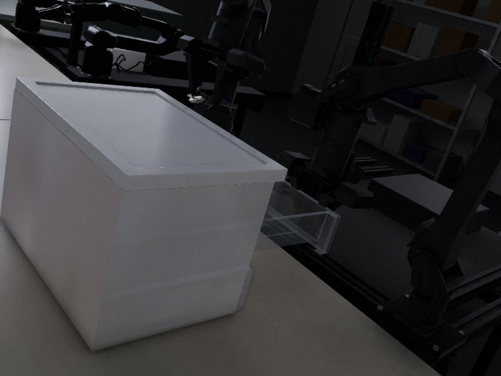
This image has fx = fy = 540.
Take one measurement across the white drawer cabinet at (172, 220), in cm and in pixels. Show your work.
True span ≈ 42.7 cm
Opposite edges: (79, 82), (234, 311)
Apparent span = √((234 - 79)² + (311 - 82)²) = 277 px
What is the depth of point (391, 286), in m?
1.04
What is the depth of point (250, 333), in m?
0.77
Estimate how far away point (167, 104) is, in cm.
89.1
